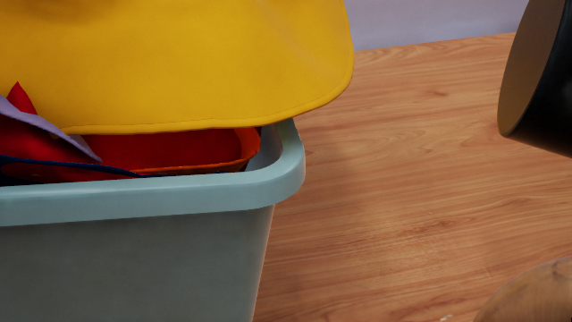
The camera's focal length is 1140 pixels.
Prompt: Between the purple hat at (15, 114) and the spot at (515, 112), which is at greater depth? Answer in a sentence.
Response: Comparing how far the purple hat at (15, 114) and the spot at (515, 112) are from the camera, the farther is the purple hat at (15, 114).

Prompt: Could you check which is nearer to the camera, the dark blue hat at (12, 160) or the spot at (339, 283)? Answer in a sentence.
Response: Between the dark blue hat at (12, 160) and the spot at (339, 283), the one closer to the camera is the dark blue hat at (12, 160).

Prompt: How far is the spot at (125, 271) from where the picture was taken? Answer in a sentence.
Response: From the lens, the spot at (125, 271) is about 55 cm away.

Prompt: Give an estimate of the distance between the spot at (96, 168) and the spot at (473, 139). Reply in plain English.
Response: Straight-line distance, the spot at (96, 168) to the spot at (473, 139): 41 cm.

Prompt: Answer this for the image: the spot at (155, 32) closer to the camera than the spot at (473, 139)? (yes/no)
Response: yes

